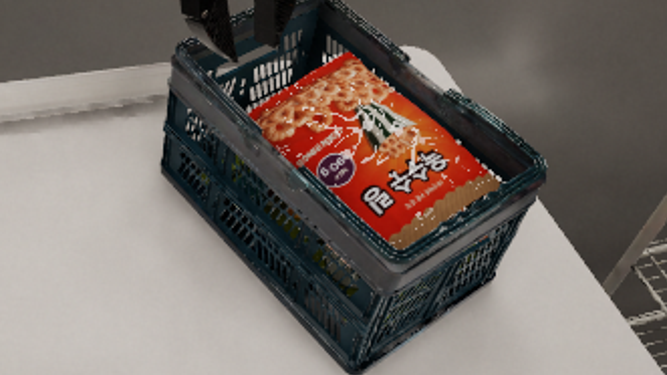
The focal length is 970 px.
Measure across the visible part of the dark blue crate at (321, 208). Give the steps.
Actual size ≈ 25.0 cm
Edges: (235, 254), (426, 77)
Size in pixels = √((426 - 235)² + (254 - 77)²) = 260 px
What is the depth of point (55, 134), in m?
1.028
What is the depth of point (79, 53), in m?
2.271
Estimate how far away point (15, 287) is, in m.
0.881
